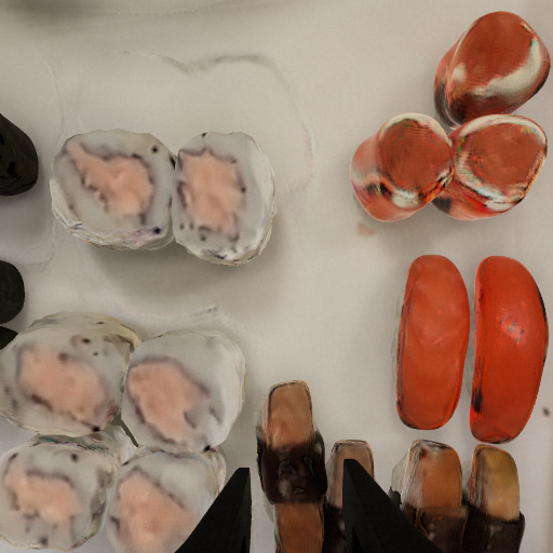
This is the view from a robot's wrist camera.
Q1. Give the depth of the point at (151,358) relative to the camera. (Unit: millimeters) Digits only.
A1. 140

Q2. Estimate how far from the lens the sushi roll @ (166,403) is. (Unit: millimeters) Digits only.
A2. 141

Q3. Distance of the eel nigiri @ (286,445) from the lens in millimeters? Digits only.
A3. 150

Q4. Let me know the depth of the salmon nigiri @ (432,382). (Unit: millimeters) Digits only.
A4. 150

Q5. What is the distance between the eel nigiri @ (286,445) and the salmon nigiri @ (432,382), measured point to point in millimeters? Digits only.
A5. 56

